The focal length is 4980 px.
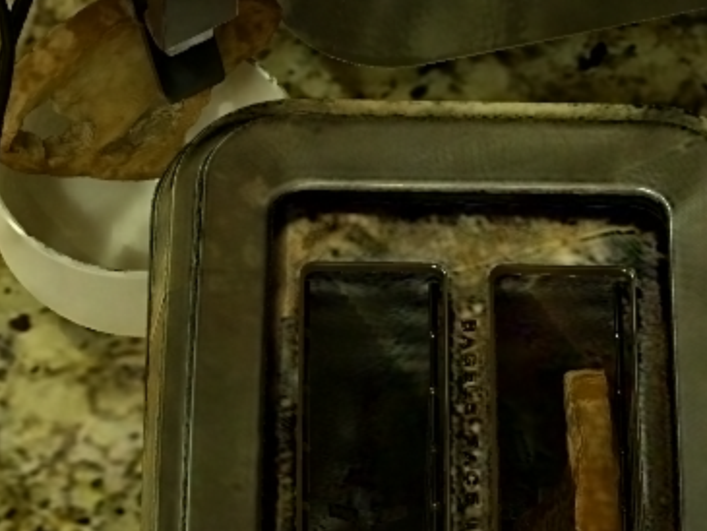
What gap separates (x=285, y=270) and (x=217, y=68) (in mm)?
194

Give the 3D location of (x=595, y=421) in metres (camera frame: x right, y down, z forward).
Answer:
(0.069, 0.044, 1.418)

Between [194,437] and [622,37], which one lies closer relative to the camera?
[194,437]

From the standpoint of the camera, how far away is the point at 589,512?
1.407 metres

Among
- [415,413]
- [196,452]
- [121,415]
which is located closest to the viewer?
[196,452]

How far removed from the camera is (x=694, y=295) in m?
1.428

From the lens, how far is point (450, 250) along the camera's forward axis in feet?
4.758

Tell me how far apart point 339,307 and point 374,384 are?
0.040 m

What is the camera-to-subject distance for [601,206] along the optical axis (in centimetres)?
146.1

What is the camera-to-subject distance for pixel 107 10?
1.610 meters

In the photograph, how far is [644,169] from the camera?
4.776 feet

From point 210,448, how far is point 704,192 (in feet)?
0.557

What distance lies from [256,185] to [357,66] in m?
0.291

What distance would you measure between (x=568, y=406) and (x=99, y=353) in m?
0.277

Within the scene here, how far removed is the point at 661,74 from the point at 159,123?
0.187 metres

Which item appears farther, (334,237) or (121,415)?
(121,415)

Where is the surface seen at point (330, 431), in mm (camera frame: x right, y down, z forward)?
(-7, 51, 1526)

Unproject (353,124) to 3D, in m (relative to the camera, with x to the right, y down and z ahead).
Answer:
(0.000, -0.041, 1.461)

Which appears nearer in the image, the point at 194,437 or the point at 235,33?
the point at 194,437

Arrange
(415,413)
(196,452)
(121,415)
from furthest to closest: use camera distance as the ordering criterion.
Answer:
(121,415) > (415,413) > (196,452)

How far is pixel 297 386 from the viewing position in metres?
1.419

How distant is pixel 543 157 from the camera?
1457mm

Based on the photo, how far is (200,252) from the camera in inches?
56.34
